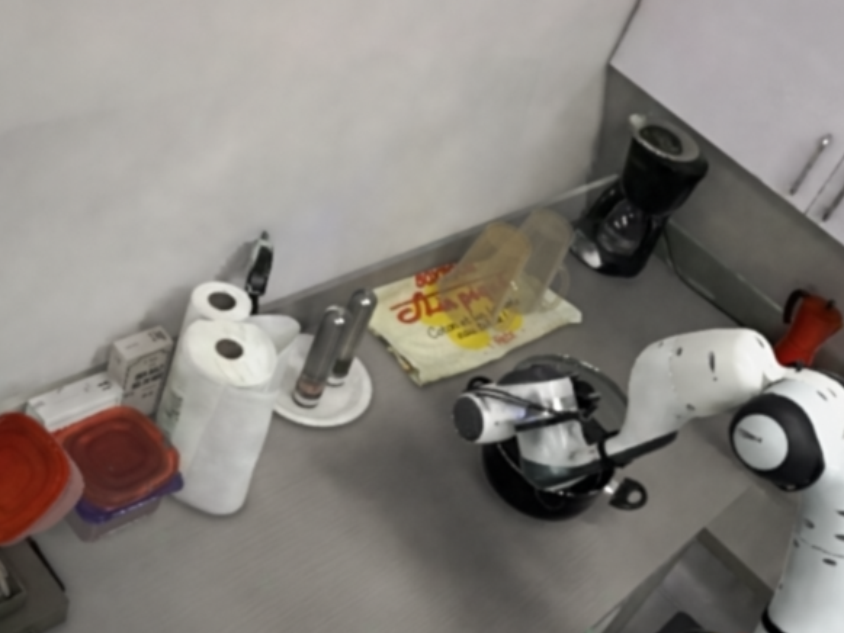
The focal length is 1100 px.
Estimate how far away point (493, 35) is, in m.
1.903
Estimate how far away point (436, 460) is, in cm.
196.6
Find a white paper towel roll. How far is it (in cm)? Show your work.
Position in the image: (228, 421)
Edges: (164, 399), (267, 430)
Size in pixels = sqrt((267 - 164)^2 + (430 - 399)^2) = 108 px
True size ≈ 15.9 cm
Depth = focal length * true size / size in pixels = 1100 * 15.9 / 108 = 161.9 cm
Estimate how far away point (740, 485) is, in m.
2.224
